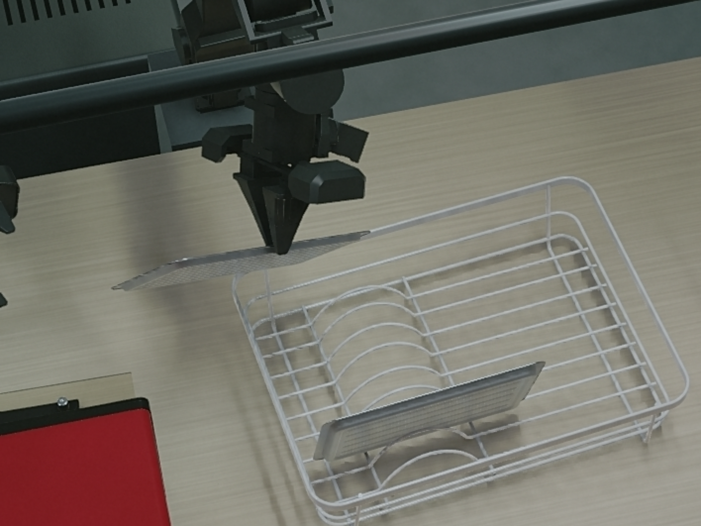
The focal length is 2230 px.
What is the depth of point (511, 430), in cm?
228.5
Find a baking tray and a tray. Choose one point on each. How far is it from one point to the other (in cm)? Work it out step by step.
Baking tray: pixel (350, 433), depth ≈ 212.9 cm
Tray: pixel (221, 268), depth ≈ 211.3 cm
Gap across the image ≈ 19.8 cm
Depth gap = 212.9 - 211.3 = 1.6 cm
Distance = √(gap across the image² + depth gap²) = √(19.8² + 1.6²) = 19.9 cm
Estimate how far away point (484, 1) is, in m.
3.64
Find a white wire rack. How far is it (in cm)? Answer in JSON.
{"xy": [447, 212], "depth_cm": 232.1}
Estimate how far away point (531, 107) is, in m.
2.54
